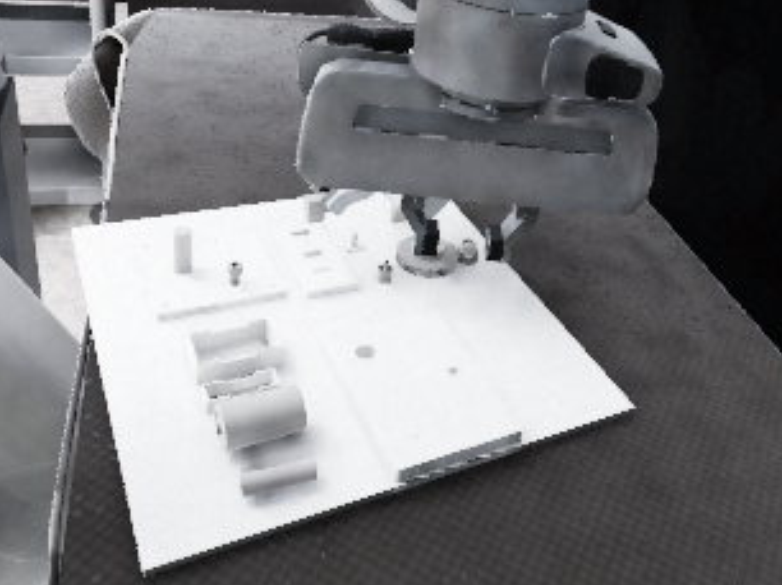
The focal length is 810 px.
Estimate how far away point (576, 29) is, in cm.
40.4
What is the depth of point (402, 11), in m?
0.726
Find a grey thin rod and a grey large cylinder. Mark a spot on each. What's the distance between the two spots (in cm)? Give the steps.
Grey thin rod: pixel (272, 478), depth ≈ 53.9 cm
Grey large cylinder: pixel (264, 407), depth ≈ 56.8 cm
Offset in the image plane ≈ 4.2 cm
Depth offset = 56.8 - 53.9 = 2.9 cm
Straight-line distance = sqrt(offset in the image plane^2 + depth offset^2) = sqrt(4.2^2 + 2.9^2) = 5.1 cm
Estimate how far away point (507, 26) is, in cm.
38.4
